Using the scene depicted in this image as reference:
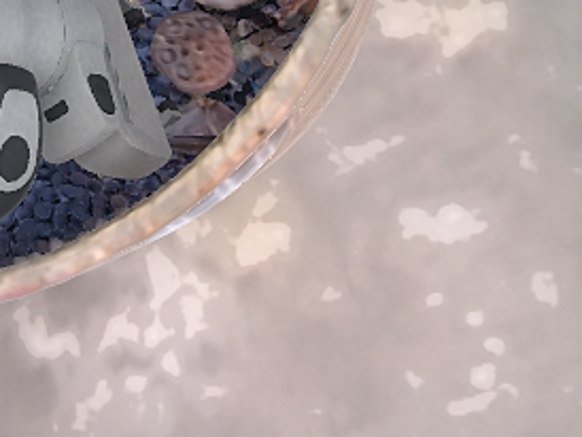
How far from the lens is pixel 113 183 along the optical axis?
3.796 feet

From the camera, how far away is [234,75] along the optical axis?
3.997ft

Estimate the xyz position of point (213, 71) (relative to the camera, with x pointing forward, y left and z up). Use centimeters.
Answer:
(118.4, 6.4, 12.3)

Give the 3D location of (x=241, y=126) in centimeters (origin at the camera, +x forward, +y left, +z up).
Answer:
(92.9, 3.3, 6.0)

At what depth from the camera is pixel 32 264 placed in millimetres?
926

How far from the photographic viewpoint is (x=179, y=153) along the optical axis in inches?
47.64

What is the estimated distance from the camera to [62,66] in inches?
40.12

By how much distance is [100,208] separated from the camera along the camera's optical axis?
45.25 inches

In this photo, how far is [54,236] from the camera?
45.10 inches

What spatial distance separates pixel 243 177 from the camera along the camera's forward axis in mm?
1008

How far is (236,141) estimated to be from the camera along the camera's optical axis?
927 millimetres
